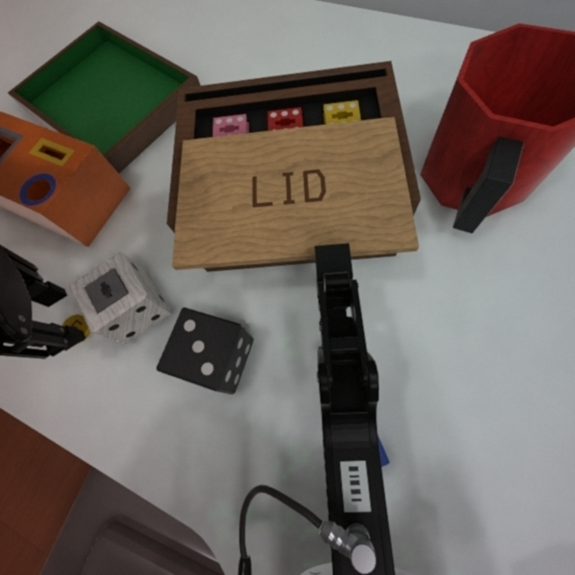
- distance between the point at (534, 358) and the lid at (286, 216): 21.4 centimetres
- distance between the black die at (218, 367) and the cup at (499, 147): 23.4 centimetres
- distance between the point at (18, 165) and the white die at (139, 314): 17.6 centimetres
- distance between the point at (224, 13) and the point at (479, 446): 54.6 centimetres
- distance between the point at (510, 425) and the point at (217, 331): 21.8 centimetres
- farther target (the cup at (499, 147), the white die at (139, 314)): The white die
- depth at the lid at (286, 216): 21.6 centimetres
